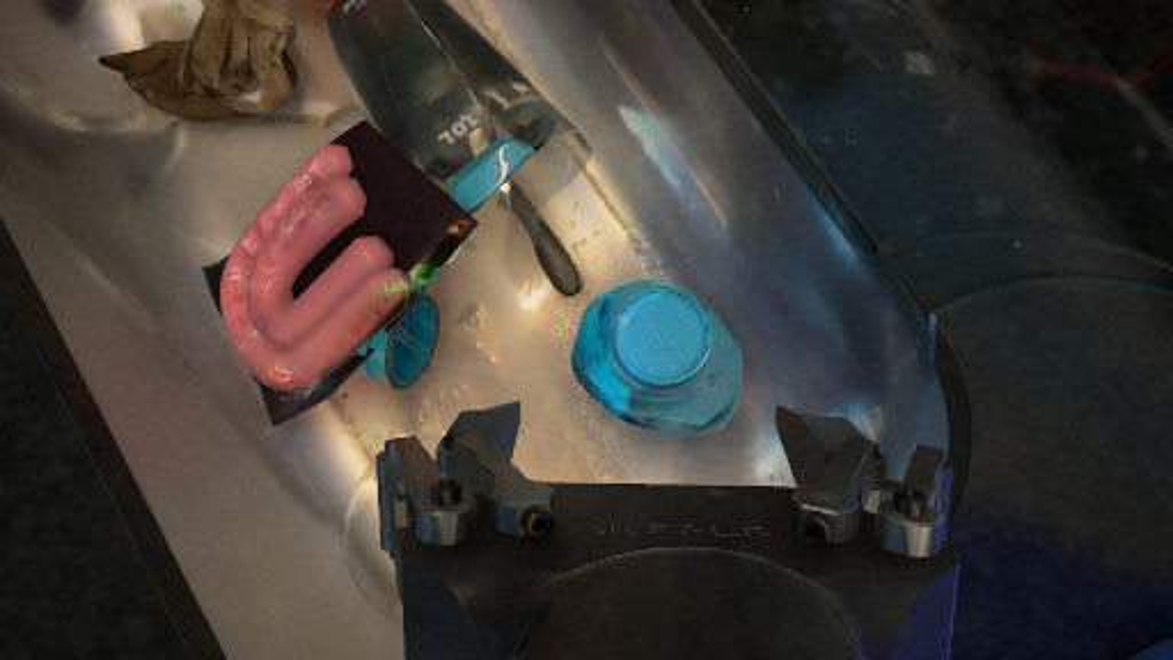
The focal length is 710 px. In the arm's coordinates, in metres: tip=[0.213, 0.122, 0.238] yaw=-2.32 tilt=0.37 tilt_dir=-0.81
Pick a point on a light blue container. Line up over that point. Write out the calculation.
Light blue container: pixel (626, 344)
Where the gripper would land: (620, 434)
Offset right in the image ≈ -0.001 m
Offset up in the image ≈ 0.040 m
Image right, in the arm's axes = (cos(yaw), sin(yaw)) = (cos(-2.32), sin(-2.32)) = (-0.681, -0.732)
Image up, in the arm's axes = (-sin(yaw), cos(yaw)) = (0.732, -0.681)
Move = offset right · image right + offset up · image up = -0.001 · (-0.681, -0.732) + 0.040 · (0.732, -0.681) = (0.030, -0.027) m
Goal = tip + move = (0.213, 0.122) + (0.030, -0.027) = (0.243, 0.095) m
Length of the move = √(0.030² + (-0.027)²) = 0.040 m
Lined up before moving (within 0.02 m)? 0.040 ≥ 0.02, so no
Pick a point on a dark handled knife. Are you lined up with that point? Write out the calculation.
Dark handled knife: pixel (567, 285)
Where the gripper would land: (620, 434)
Offset right in the image ≈ -0.036 m
Offset up in the image ≈ 0.093 m
Image right, in the arm's axes = (cos(yaw), sin(yaw)) = (cos(-2.32), sin(-2.32)) = (-0.681, -0.732)
Image up, in the arm's axes = (-sin(yaw), cos(yaw)) = (0.732, -0.681)
Move = offset right · image right + offset up · image up = -0.036 · (-0.681, -0.732) + 0.093 · (0.732, -0.681) = (0.093, -0.037) m
Goal = tip + move = (0.213, 0.122) + (0.093, -0.037) = (0.306, 0.085) m
Length of the move = √(0.093² + (-0.037)²) = 0.100 m
Lined up (within 0.02 m)? 0.100 ≥ 0.02, so no
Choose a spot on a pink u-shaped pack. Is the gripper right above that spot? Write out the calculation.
Pink u-shaped pack: pixel (296, 280)
Where the gripper would land: (620, 434)
Offset right in the image ≈ -0.196 m
Offset up in the image ≈ 0.086 m
Image right, in the arm's axes = (cos(yaw), sin(yaw)) = (cos(-2.32), sin(-2.32)) = (-0.681, -0.732)
Image up, in the arm's axes = (-sin(yaw), cos(yaw)) = (0.732, -0.681)
Move = offset right · image right + offset up · image up = -0.196 · (-0.681, -0.732) + 0.086 · (0.732, -0.681) = (0.196, 0.085) m
Goal = tip + move = (0.213, 0.122) + (0.196, 0.085) = (0.409, 0.207) m
Length of the move = √(0.196² + 0.085²) = 0.214 m
Lined up (within 0.02 m)? 0.214 ≥ 0.02, so no
